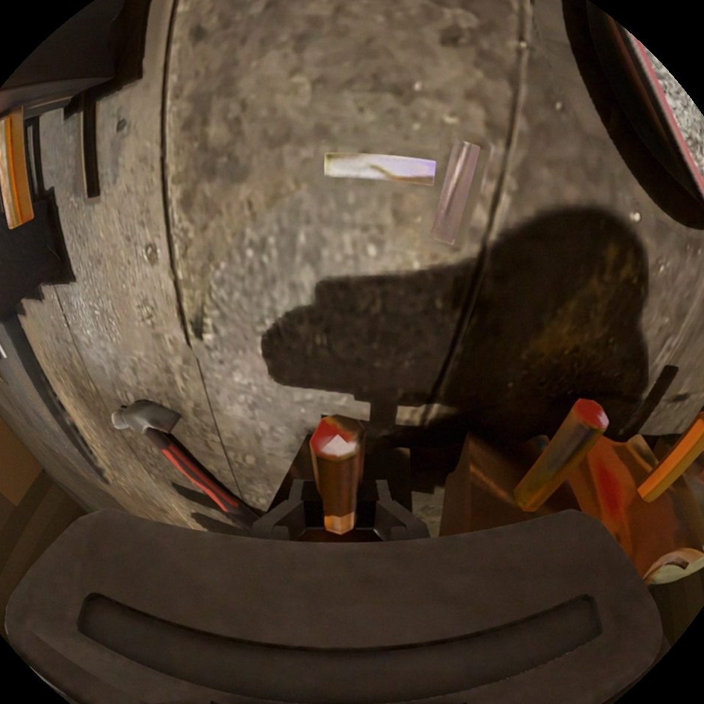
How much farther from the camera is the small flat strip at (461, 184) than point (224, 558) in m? 0.046 metres.
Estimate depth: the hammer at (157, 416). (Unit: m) 0.243 metres.
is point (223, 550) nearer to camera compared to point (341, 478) Yes.
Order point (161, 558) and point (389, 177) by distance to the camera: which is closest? Point (161, 558).
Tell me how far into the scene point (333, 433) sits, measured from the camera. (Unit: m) 0.104 metres.
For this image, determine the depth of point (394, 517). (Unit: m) 0.103 metres.
